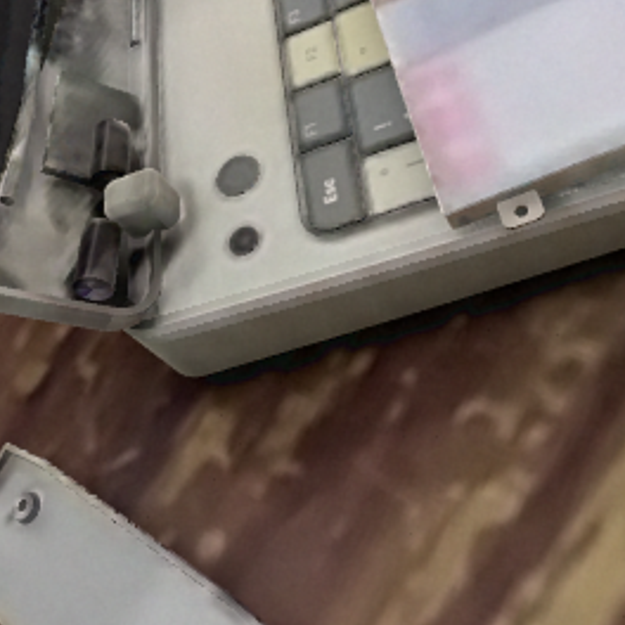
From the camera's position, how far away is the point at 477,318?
0.174 meters

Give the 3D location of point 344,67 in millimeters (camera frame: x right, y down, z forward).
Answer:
(6, -44, 179)

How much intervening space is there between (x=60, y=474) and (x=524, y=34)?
0.384 ft

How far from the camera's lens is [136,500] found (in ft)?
0.624

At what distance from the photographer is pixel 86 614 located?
0.183 m

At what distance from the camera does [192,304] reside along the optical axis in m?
0.170

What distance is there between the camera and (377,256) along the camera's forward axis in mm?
160

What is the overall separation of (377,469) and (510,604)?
0.029m

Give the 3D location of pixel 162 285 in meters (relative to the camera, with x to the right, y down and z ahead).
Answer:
(-0.026, -0.005, 0.174)

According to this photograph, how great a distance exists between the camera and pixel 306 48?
0.605 feet

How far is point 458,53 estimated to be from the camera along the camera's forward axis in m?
0.163

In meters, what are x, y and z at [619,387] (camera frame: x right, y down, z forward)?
(0.044, 0.010, 0.159)

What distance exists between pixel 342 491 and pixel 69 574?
0.055 m

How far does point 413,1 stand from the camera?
172mm

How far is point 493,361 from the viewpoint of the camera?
6.68 inches

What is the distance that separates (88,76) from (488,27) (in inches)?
3.20
